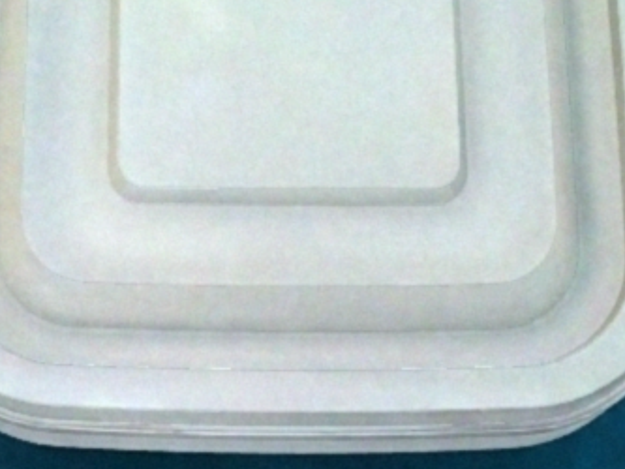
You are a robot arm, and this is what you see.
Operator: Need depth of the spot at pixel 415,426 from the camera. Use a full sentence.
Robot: The distance from the camera to the spot at pixel 415,426 is 7.7 inches.
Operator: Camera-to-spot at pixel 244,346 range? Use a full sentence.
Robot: The spot at pixel 244,346 lies at roughly 7.9 inches from the camera.
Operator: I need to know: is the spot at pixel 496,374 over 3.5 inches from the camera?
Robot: yes
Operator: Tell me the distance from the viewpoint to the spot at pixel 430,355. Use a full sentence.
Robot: By my estimate, the spot at pixel 430,355 is 7.9 inches from the camera.
